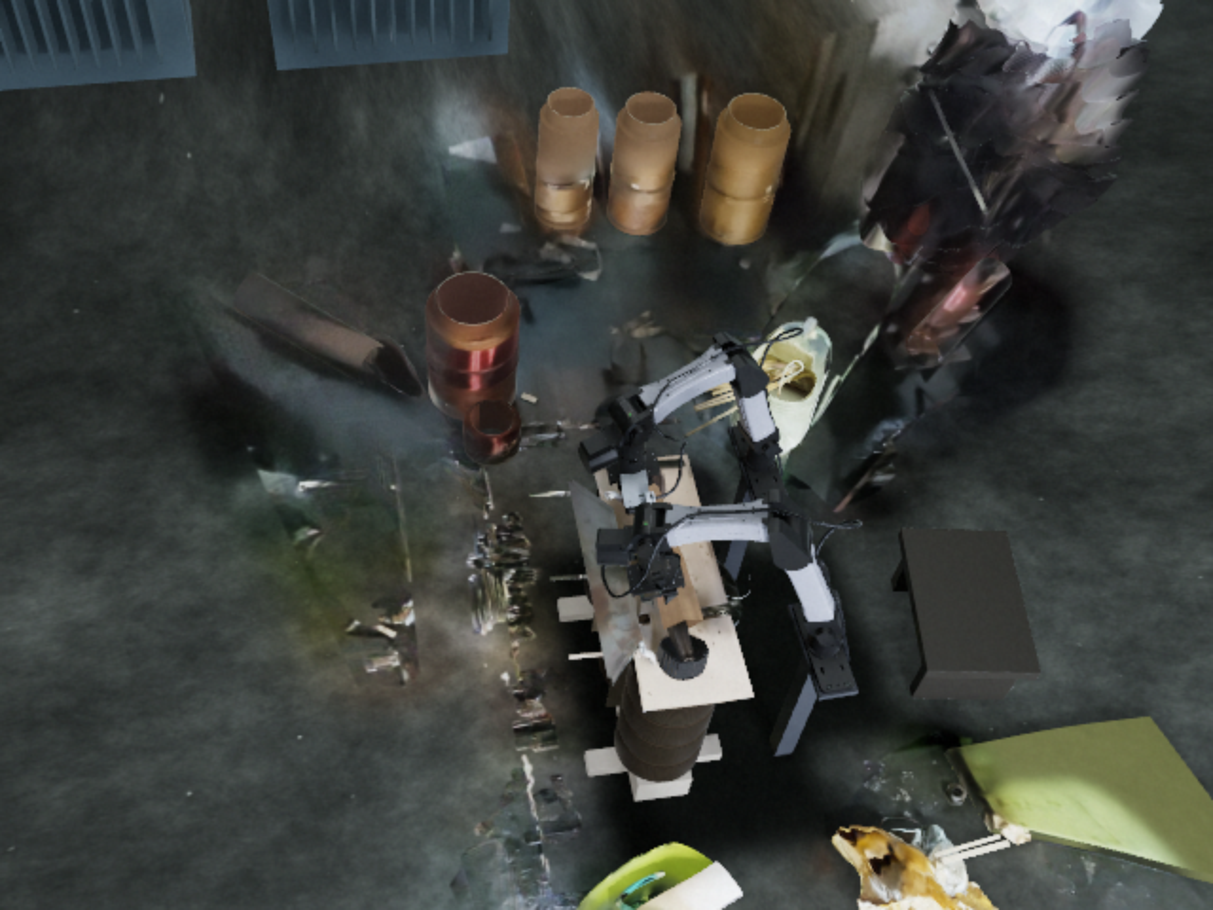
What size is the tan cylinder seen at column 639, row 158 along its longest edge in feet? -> 1.4 ft
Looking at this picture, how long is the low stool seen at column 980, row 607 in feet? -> 1.3 ft
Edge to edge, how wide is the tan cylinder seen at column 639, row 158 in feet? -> 0.6 ft
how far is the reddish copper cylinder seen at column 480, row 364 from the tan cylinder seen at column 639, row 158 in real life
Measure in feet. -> 2.8 ft
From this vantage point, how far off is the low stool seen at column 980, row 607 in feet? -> 10.0 ft
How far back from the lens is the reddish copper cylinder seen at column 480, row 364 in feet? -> 10.9 ft
